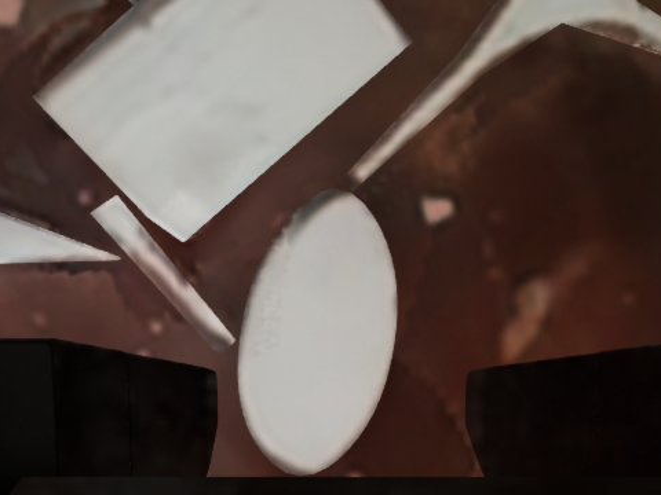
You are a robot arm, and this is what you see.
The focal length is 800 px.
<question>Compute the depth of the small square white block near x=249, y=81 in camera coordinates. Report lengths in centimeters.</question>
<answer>About 14.4 cm</answer>
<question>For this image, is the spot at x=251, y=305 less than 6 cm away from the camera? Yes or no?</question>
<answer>No</answer>
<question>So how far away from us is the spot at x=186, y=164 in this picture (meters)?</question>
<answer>About 0.145 m</answer>
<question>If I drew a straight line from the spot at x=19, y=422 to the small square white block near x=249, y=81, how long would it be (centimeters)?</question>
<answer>About 8.5 cm</answer>
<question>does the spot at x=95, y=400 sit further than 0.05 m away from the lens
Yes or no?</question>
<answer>Yes</answer>
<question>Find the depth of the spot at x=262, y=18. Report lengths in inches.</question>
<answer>About 5.6 in</answer>
